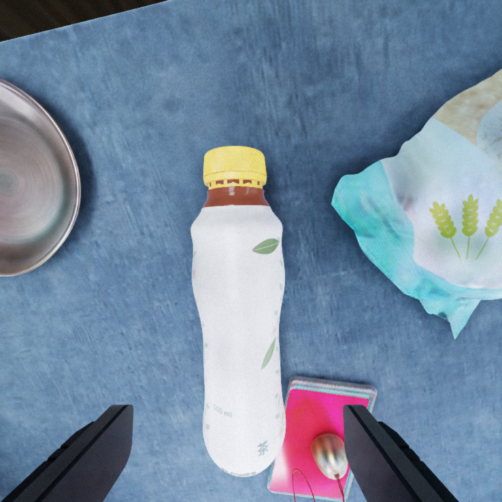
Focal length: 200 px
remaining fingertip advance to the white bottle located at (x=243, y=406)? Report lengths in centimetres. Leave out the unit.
3.5
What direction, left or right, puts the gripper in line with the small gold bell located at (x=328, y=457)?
right
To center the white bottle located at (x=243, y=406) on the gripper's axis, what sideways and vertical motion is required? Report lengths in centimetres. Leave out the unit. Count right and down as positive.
0.1, 1.9
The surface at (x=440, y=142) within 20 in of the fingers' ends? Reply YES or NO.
YES
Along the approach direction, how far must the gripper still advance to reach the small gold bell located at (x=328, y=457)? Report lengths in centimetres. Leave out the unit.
9.1
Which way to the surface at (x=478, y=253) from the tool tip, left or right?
right
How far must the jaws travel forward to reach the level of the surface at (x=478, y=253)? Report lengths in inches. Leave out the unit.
1.3
